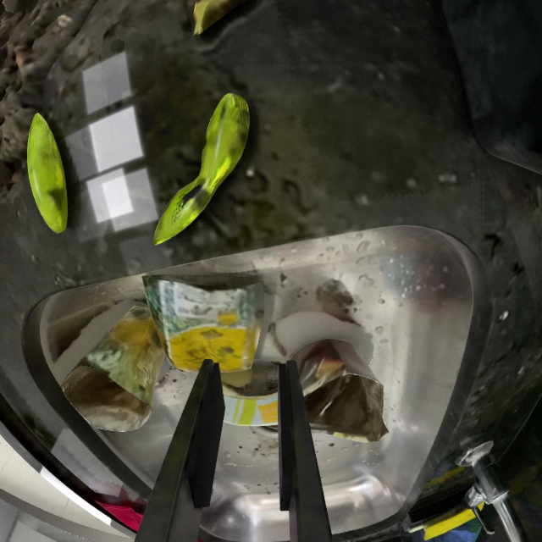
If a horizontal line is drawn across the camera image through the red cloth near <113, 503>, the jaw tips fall above it.
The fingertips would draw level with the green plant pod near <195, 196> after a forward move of 1.0 cm.
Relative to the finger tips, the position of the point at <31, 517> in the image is lower.
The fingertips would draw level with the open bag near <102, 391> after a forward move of 6.2 cm.
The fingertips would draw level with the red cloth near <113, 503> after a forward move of 1.3 cm.
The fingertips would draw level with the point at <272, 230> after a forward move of 2.3 cm.
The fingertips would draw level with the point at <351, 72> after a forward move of 2.2 cm.
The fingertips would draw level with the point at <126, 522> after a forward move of 0.9 cm.
